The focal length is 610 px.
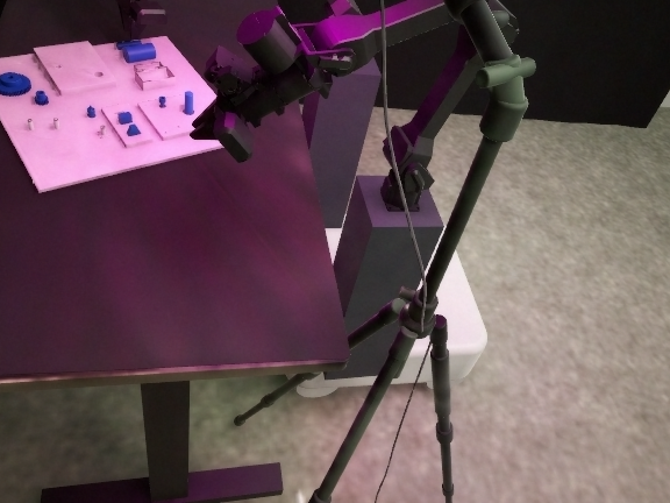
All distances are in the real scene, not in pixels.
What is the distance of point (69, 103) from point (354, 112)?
64.9 centimetres

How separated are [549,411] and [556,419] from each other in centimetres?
3.0

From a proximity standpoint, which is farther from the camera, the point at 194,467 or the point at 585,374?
the point at 585,374

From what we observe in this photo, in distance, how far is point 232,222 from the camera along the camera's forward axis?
103.4 cm

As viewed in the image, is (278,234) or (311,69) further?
(278,234)

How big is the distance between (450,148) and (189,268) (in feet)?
6.175

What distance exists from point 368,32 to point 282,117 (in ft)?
1.512

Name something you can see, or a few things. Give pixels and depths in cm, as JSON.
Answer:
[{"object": "light stand", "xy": [508, 87], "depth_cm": 57.5}, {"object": "large blue disc", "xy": [2, 82], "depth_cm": 113.6}, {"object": "large blue cylinder", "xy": [135, 56], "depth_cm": 126.4}]

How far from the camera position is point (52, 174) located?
1028mm

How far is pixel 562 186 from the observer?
2.586 m

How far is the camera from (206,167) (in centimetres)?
111.7

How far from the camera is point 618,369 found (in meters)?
1.954

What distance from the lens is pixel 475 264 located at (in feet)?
7.106

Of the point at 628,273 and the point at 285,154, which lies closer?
the point at 285,154

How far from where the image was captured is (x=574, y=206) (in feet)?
8.221

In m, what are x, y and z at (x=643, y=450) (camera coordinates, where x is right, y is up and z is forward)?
(0.912, -0.586, 1.764)

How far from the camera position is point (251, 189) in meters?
1.099

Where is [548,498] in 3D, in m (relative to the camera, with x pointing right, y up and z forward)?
(0.571, -0.661, 1.611)
